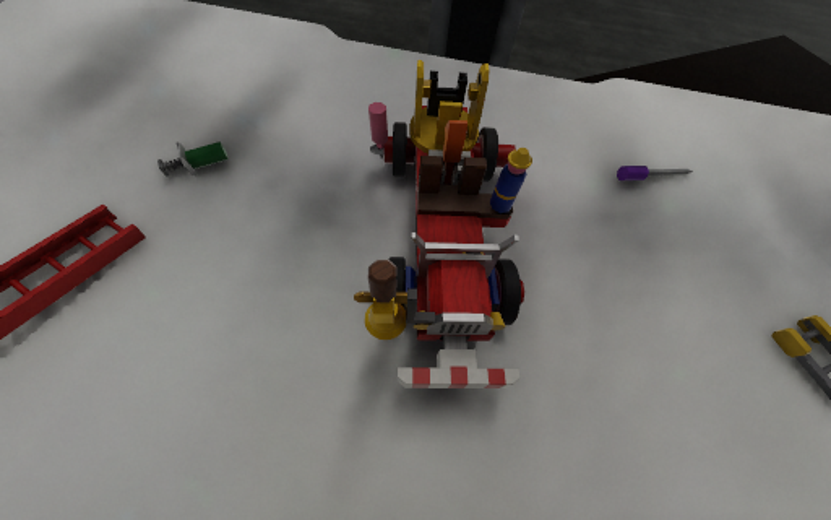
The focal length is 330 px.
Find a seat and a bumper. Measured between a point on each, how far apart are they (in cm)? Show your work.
Seat: at (430, 194), depth ~ 25.1 cm
Bumper: at (452, 372), depth ~ 19.5 cm
Gap in the image plane ~ 11.6 cm
Depth gap = 25.1 - 19.5 = 5.6 cm
Total distance = sqrt(gap in the image plane**2 + depth gap**2) = sqrt(11.6**2 + 5.6**2) = 12.9 cm
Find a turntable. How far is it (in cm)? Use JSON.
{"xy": [434, 116], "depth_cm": 29.4}
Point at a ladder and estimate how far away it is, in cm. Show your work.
Position in the image: (94, 264)
Edges: (40, 241), (74, 289)
Span in the image = sqrt((74 - 40)**2 + (289 - 241)**2) = 59 px
True span ~ 4.5 cm
Depth = focal length * true span / span in the image = 330 * 4.5 / 59 = 25.2 cm
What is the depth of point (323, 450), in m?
0.211
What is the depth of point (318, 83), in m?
0.386
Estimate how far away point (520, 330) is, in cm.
25.6
